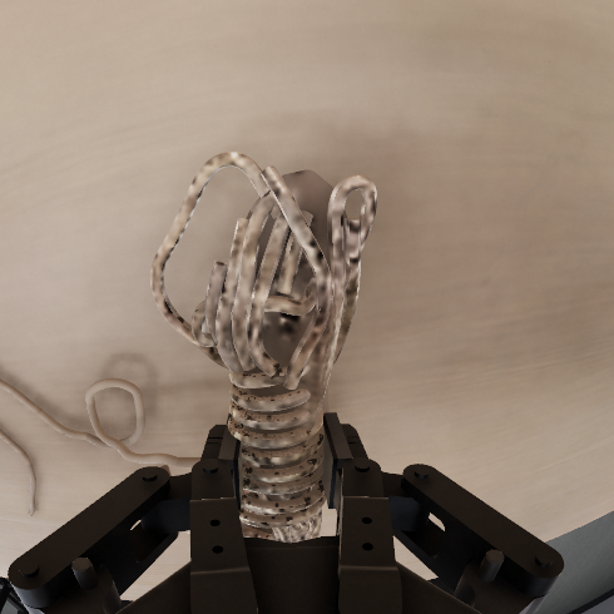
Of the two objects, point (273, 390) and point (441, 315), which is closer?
point (273, 390)

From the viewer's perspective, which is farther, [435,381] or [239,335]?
[435,381]

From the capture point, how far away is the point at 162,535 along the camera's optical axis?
100 mm

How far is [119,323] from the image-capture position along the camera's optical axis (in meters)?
0.19

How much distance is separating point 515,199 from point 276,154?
13.0 centimetres

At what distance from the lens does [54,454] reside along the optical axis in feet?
0.73

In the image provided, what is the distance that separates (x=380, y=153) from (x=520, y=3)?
130mm

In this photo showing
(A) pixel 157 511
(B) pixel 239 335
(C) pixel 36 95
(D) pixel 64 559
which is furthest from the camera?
(C) pixel 36 95

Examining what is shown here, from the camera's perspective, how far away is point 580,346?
0.749ft

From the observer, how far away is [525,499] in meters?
0.28

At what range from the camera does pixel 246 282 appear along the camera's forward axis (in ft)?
0.39

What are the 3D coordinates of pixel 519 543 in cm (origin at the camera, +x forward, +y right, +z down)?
(7.5, 5.5, 5.8)

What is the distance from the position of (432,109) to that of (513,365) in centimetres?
16.1

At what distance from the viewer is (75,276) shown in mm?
180

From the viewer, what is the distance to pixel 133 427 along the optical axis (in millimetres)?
217

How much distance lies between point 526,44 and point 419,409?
22.5cm

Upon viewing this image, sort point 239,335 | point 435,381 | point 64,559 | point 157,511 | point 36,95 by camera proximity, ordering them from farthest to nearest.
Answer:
1. point 435,381
2. point 36,95
3. point 239,335
4. point 157,511
5. point 64,559

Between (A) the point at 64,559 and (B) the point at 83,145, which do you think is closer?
(A) the point at 64,559

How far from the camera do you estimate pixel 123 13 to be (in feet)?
0.44

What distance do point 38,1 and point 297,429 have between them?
0.796 ft

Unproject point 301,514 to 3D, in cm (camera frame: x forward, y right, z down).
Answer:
(13.5, -0.1, 8.0)

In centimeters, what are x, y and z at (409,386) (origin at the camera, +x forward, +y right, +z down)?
(22.3, 6.1, 4.7)

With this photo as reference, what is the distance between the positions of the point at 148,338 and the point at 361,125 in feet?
0.51
